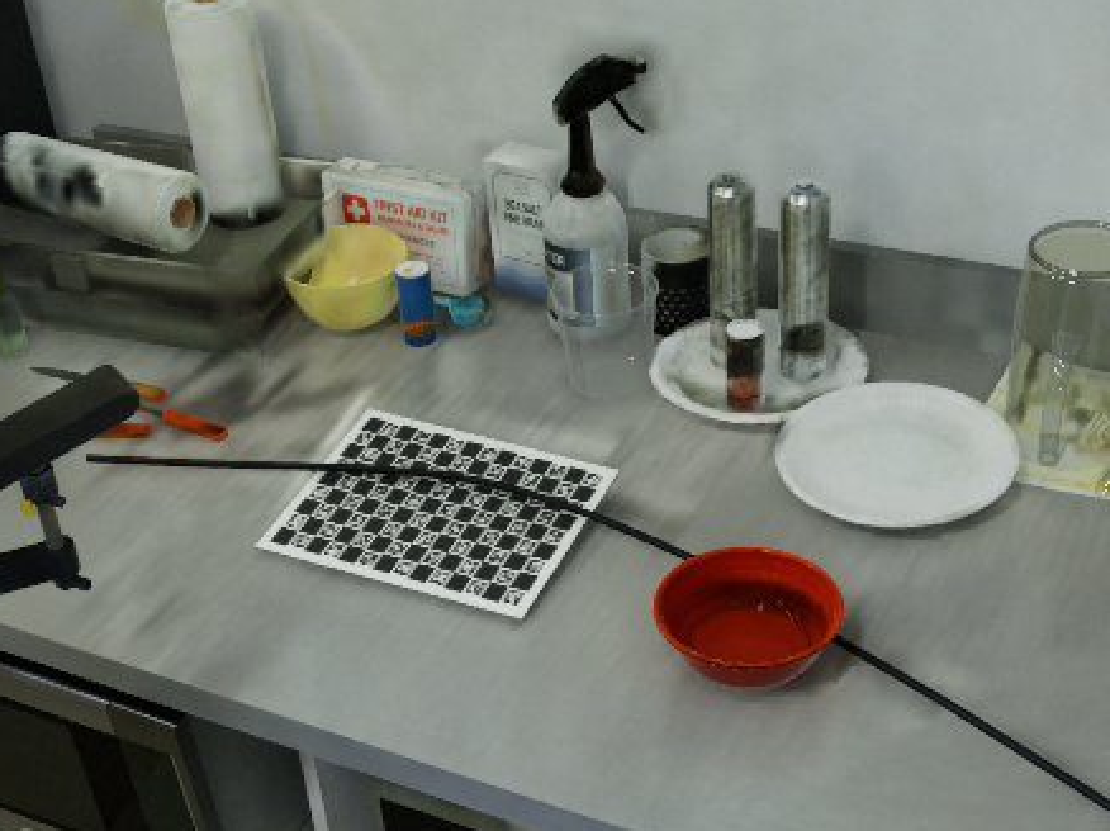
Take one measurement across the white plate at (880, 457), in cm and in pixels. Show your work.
Actual size: about 23.1 cm
Opposite edges: (775, 456), (1018, 456)
Apparent size = 1018 - 775 = 243 px
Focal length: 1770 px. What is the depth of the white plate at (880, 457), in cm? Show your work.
Depth = focal length * actual size / apparent size = 1770 * 23.1 / 243 = 168.3 cm
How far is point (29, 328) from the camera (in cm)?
216.2
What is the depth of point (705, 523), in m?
1.72
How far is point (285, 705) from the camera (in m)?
1.57
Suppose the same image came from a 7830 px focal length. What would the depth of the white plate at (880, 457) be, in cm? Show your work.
Depth = focal length * actual size / apparent size = 7830 * 23.1 / 243 = 744.3 cm
